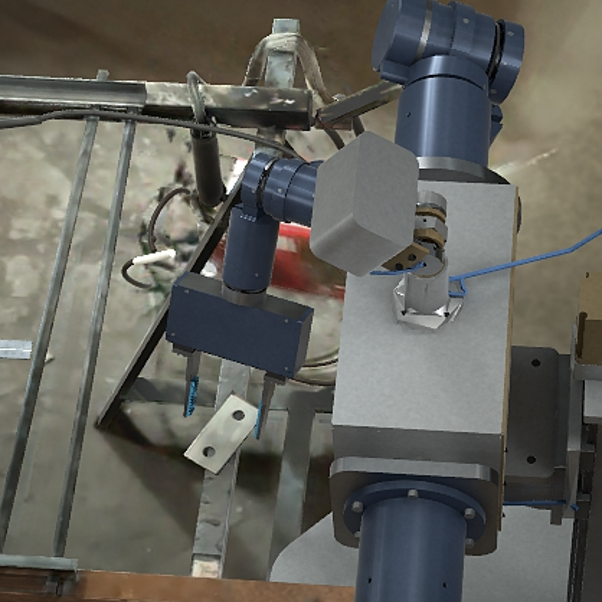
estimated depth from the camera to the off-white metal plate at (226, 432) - 281 centimetres
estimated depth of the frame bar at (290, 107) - 301 centimetres
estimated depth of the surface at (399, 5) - 259 centimetres
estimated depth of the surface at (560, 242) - 392 centimetres
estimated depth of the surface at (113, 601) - 267 centimetres
